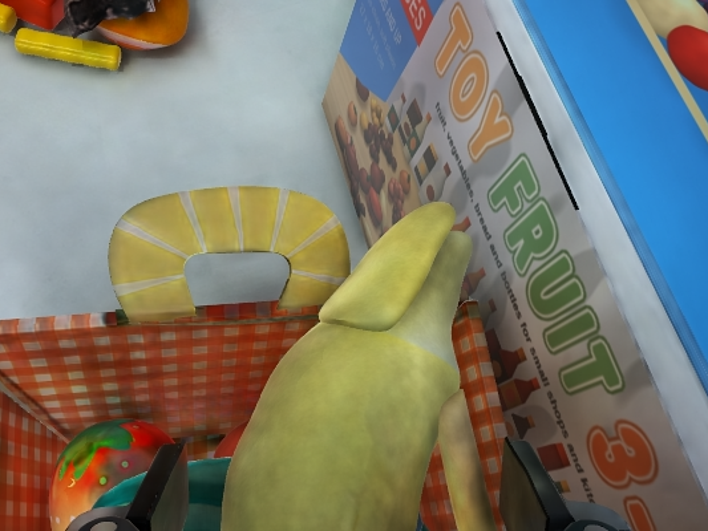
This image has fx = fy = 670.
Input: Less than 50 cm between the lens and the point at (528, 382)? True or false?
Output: True
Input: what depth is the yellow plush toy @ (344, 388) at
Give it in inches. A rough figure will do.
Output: 7 in
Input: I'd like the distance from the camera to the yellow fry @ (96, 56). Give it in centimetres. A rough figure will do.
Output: 35 cm
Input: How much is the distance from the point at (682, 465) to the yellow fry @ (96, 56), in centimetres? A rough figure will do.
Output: 33 cm
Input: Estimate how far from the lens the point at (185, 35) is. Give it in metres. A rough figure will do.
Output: 0.38 m
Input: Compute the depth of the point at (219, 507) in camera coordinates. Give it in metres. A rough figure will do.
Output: 0.20 m
